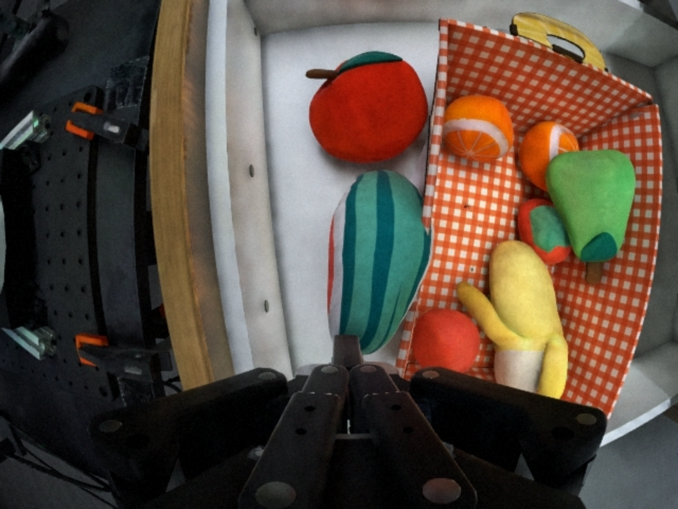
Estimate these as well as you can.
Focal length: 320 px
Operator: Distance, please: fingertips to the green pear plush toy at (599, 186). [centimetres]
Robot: 18.2 centimeters.
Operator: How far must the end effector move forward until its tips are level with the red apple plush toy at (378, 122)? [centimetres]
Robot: 5.2 centimeters.
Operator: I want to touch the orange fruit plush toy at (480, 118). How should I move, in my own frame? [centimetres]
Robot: 9.0 centimeters to the right; 13.1 centimeters up; 5.5 centimeters forward.
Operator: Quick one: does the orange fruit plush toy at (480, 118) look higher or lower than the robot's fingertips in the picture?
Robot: Higher.
